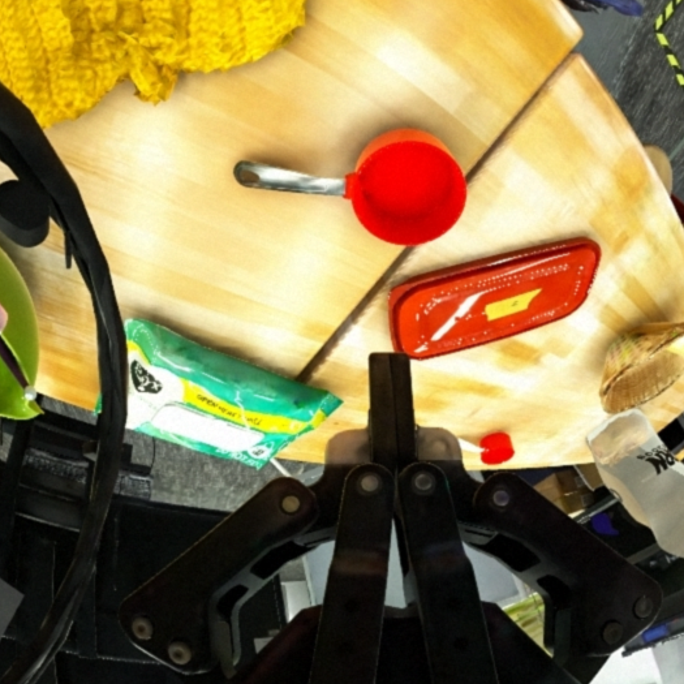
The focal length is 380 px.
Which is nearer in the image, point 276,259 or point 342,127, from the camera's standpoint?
point 342,127

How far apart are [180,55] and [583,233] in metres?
0.375

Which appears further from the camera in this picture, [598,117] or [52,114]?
[598,117]

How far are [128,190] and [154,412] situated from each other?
0.700 feet

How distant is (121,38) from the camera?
0.129 m

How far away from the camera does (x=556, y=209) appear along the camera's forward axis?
291mm

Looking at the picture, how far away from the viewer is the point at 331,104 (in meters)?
0.205

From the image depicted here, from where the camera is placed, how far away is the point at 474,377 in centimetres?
47.2

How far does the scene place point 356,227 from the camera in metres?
0.280

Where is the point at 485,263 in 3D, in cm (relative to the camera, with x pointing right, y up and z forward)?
(12.6, 6.7, 31.3)

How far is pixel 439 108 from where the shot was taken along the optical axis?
8.47 inches

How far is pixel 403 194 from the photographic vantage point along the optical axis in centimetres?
25.2

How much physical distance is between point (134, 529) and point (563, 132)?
4.382ft

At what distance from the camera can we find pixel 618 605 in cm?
5.5

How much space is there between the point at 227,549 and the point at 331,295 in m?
0.268

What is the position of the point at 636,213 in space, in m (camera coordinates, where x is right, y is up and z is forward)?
(0.316, 0.129, 0.306)

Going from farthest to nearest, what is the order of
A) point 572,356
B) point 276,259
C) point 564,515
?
point 572,356, point 276,259, point 564,515

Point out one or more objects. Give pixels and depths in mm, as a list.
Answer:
- yellow knitted cloth [61,31]: 109 mm
- red lid [571,269]: 333 mm
- bag [623,455]: 724 mm
- wicker basket [637,339]: 439 mm
